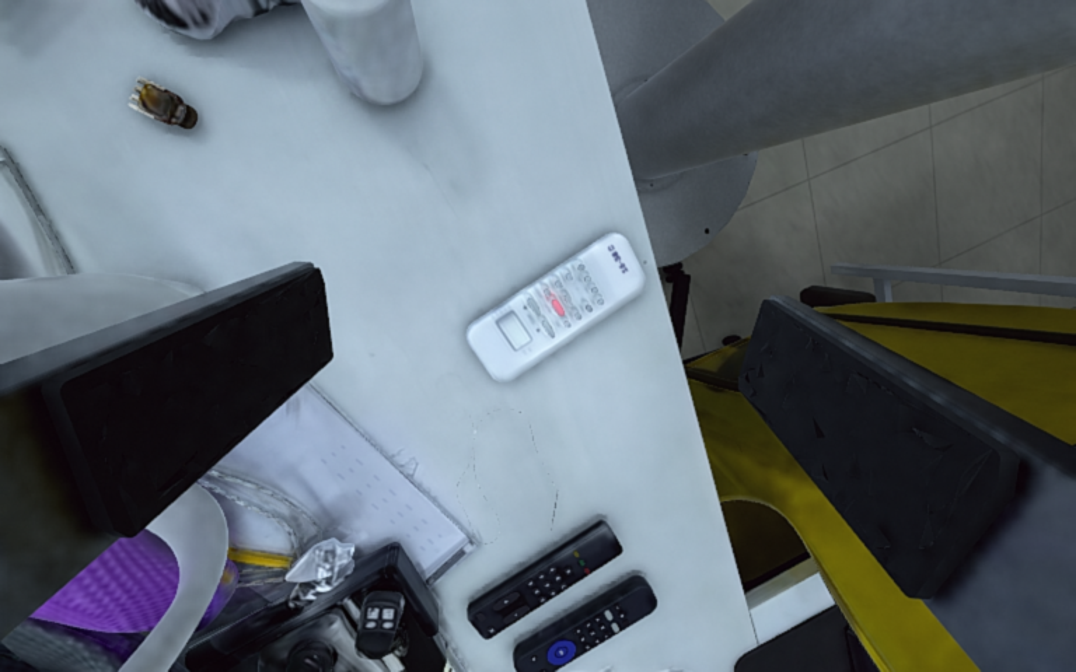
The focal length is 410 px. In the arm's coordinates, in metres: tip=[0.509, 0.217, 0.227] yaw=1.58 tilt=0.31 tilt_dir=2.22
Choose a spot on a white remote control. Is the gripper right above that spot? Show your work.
White remote control: at (507, 336)
Going straight down, the gripper lands at: (472, 266)
Error right in the image ≈ 0.026 m
Error up in the image ≈ -0.047 m
Image right, in the arm's axes = (cos(yaw), sin(yaw)) = (cos(1.58), sin(1.58)) = (-0.009, 1.000)
Image up, in the arm's axes = (-sin(yaw), cos(yaw)) = (-1.000, -0.009)
Move = error right · image right + error up · image up = 0.026 · (-0.009, 1.000) + (-0.047) · (-1.000, -0.009) = (0.047, 0.026) m
Goal = tip + move = (0.509, 0.217) + (0.047, 0.026) = (0.556, 0.243) m
Distance to move = √(0.047² + 0.026²) = 0.054 m
Lined up (within 0.02 m)? 0.054 ≥ 0.02, so no
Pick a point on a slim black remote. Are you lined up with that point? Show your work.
Slim black remote: at (591, 556)
Going straight down, the gripper lands at: (472, 266)
Error right in the image ≈ 0.109 m
Error up in the image ≈ -0.241 m
Image right, in the arm's axes = (cos(yaw), sin(yaw)) = (cos(1.58), sin(1.58)) = (-0.009, 1.000)
Image up, in the arm's axes = (-sin(yaw), cos(yaw)) = (-1.000, -0.009)
Move = error right · image right + error up · image up = 0.109 · (-0.009, 1.000) + (-0.241) · (-1.000, -0.009) = (0.240, 0.111) m
Goal = tip + move = (0.509, 0.217) + (0.240, 0.111) = (0.749, 0.328) m
Distance to move = √(0.240² + 0.111²) = 0.264 m
Lined up (within 0.02 m)? 0.264 ≥ 0.02, so no
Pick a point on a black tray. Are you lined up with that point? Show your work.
Black tray: at (388, 563)
Going straight down, the gripper lands at: (472, 266)
Error right in the image ≈ -0.056 m
Error up in the image ≈ -0.216 m
Image right, in the arm's axes = (cos(yaw), sin(yaw)) = (cos(1.58), sin(1.58)) = (-0.009, 1.000)
Image up, in the arm's axes = (-sin(yaw), cos(yaw)) = (-1.000, -0.009)
Move = error right · image right + error up · image up = -0.056 · (-0.009, 1.000) + (-0.216) · (-1.000, -0.009) = (0.217, -0.054) m
Goal = tip + move = (0.509, 0.217) + (0.217, -0.054) = (0.726, 0.163) m
Distance to move = √(0.217² + (-0.054)²) = 0.224 m
Lined up (within 0.02 m)? 0.224 ≥ 0.02, so no
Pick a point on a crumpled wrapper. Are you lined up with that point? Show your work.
Crumpled wrapper: at (324, 569)
Going straight down, the gripper lands at: (472, 266)
Error right in the image ≈ -0.092 m
Error up in the image ≈ -0.194 m
Image right, in the arm's axes = (cos(yaw), sin(yaw)) = (cos(1.58), sin(1.58)) = (-0.009, 1.000)
Image up, in the arm's axes = (-sin(yaw), cos(yaw)) = (-1.000, -0.009)
Move = error right · image right + error up · image up = -0.092 · (-0.009, 1.000) + (-0.194) · (-1.000, -0.009) = (0.195, -0.090) m
Goal = tip + move = (0.509, 0.217) + (0.195, -0.090) = (0.704, 0.127) m
Distance to move = √(0.195² + (-0.090)²) = 0.215 m
Lined up (within 0.02 m)? 0.215 ≥ 0.02, so no
